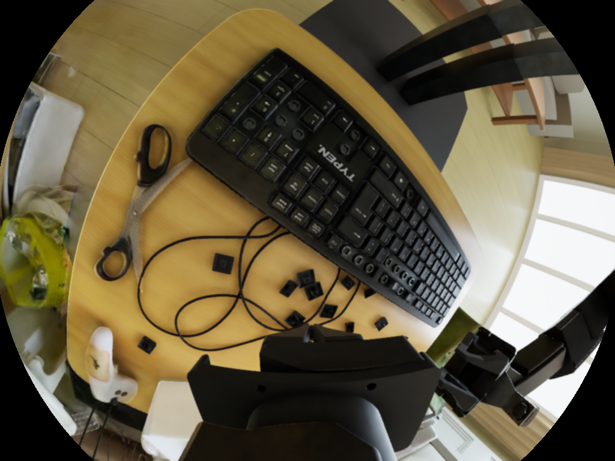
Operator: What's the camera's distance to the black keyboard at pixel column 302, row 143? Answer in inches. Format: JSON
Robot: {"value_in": 7.0}
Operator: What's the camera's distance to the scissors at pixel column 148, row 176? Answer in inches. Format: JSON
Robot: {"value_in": 5.6}
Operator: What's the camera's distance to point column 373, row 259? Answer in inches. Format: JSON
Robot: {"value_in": 8.7}
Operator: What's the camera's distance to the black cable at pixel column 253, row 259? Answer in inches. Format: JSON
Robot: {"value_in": 7.7}
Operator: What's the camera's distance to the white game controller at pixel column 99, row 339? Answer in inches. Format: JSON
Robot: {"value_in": 5.2}
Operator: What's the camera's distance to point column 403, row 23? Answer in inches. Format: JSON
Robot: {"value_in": 17.0}
